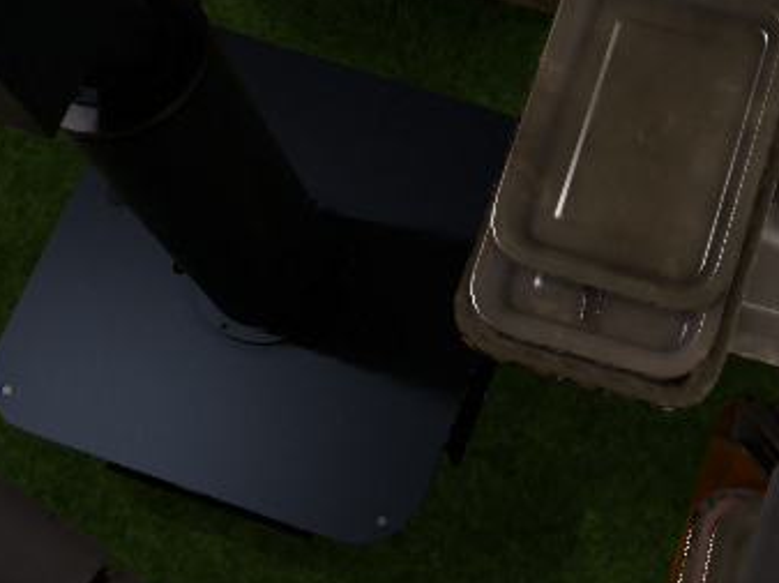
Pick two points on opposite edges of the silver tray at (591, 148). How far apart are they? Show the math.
Real size ≈ 18.6 cm
Opposite edges: (528, 94), (764, 162)
Size in pixels = √((764 − 528)² + (162 − 94)²) = 246 px
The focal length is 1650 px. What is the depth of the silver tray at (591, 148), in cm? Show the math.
Distance = focal length × real size ÷ size in pixels = 1650 × 18.6 ÷ 246 = 124.8 cm
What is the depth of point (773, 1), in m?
1.268
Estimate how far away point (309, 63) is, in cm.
200.9
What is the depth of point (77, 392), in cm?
185.9
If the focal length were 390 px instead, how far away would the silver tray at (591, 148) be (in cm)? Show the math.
Distance = focal length × real size ÷ size in pixels = 390 × 18.6 ÷ 246 = 29.5 cm
